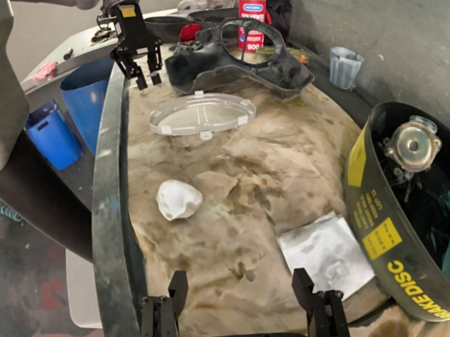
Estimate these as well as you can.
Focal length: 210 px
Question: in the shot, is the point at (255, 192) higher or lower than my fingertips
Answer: The point at (255, 192) is higher in the shot.

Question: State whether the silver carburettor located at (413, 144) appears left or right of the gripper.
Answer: I'd say right.

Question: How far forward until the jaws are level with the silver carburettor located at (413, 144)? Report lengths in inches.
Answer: 3.8 in from the fingertips.

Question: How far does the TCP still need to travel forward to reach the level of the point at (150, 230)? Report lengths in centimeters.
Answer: Something like 10.9 cm.

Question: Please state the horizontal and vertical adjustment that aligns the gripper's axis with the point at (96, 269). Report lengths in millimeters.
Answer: Aligning the claw with the point at (96, 269) in the gripper frame takes 170 mm to the left and 61 mm down.

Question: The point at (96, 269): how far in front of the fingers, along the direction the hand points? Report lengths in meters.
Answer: About 0.077 m along the axis.

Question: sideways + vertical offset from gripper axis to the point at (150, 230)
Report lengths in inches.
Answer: Go 3.9 in to the left and 0.6 in down.

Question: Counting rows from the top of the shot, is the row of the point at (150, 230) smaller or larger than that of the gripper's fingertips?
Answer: The row number is smaller for the point at (150, 230).

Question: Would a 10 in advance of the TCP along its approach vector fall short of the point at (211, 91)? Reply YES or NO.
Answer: YES

